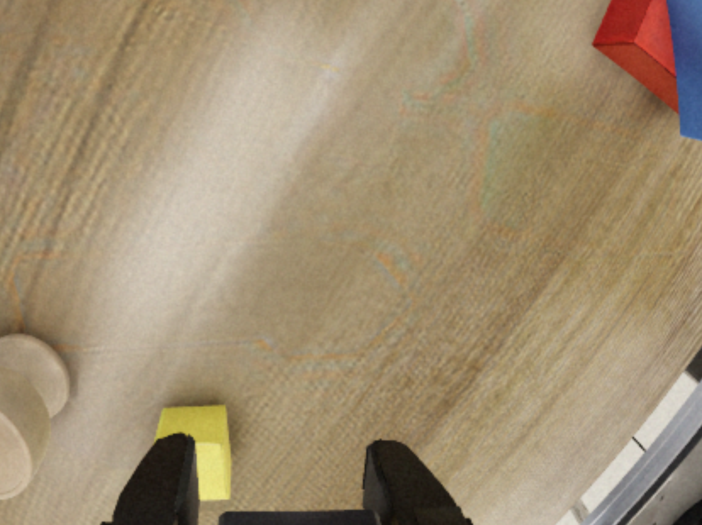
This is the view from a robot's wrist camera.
What's the camera's distance to the red rectangular block at [628, 16]?
192 mm
Which is at less depth: the point at [66, 90] or the point at [568, 138]?
The point at [66, 90]
So how far away from us is the point at [26, 192] in this picture?
197 mm
how far between the red rectangular block at [628, 16] and the point at [173, 498]
224 mm
The point at [173, 498] or the point at [499, 151]: which one is nearer the camera?
The point at [173, 498]
